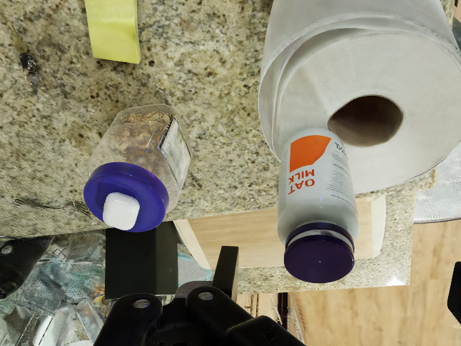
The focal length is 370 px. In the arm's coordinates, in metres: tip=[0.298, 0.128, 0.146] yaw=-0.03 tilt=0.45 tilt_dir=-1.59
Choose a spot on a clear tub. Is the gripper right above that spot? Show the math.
Clear tub: pixel (138, 132)
Going straight down, the gripper lands at: (318, 112)
Offset right in the image: about -0.218 m
Offset up in the image: about -0.152 m
Image right, in the arm's axes = (cos(yaw), sin(yaw)) = (cos(-0.03), sin(-0.03)) = (1.000, -0.030)
Image up, in the arm's axes = (-sin(yaw), cos(yaw)) = (0.030, 1.000)
Move = offset right * image right + offset up * image up = -0.218 * (1.000, -0.030) + (-0.152) * (0.030, 1.000) = (-0.223, -0.145) m
New position = tip + move = (0.298, 0.128) + (-0.223, -0.145) = (0.075, -0.017) m
Distance to move = sqrt((-0.223)^2 + (-0.145)^2) = 0.266 m
Lined up (within 0.02 m)? 0.266 >= 0.02, so no
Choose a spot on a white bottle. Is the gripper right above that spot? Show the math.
White bottle: pixel (317, 153)
Going straight down, the gripper lands at: (318, 112)
Offset right in the image: about -0.002 m
Offset up in the image: about -0.009 m
Image right, in the arm's axes = (cos(yaw), sin(yaw)) = (cos(-0.03), sin(-0.03)) = (1.000, -0.030)
Image up, in the arm's axes = (-sin(yaw), cos(yaw)) = (0.030, 1.000)
Move = offset right * image right + offset up * image up = -0.002 * (1.000, -0.030) + (-0.009) * (0.030, 1.000) = (-0.002, -0.009) m
New position = tip + move = (0.298, 0.128) + (-0.002, -0.009) = (0.296, 0.119) m
Distance to move = sqrt((-0.002)^2 + (-0.009)^2) = 0.009 m
Lined up (within 0.02 m)? 0.009 < 0.02, so yes
